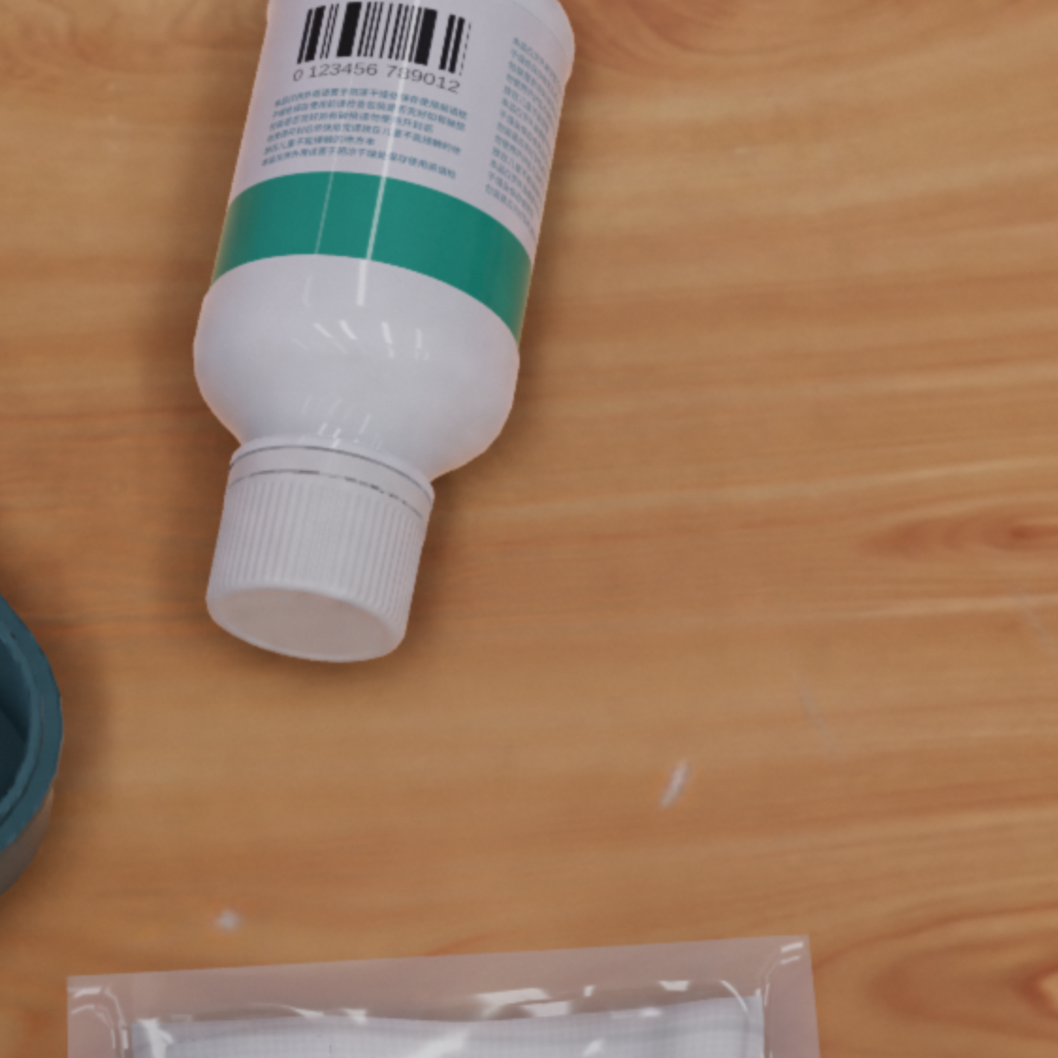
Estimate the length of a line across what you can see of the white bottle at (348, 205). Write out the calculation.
Real span: about 4.3 cm
Opposite edges: (231, 185), (538, 239)
Span in the image = sqrt((538 - 231)^2 + (239 - 185)^2) = 312 px
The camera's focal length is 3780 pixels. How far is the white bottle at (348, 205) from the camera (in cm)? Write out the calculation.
Distance = focal length * real span / span in the image = 3780 * 4.3 / 312 = 52.1 cm
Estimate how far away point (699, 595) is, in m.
0.54
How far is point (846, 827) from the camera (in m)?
0.53
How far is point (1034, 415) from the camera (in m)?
0.56
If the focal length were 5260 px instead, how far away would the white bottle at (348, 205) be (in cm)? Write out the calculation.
Distance = focal length * real span / span in the image = 5260 * 4.3 / 312 = 72.5 cm
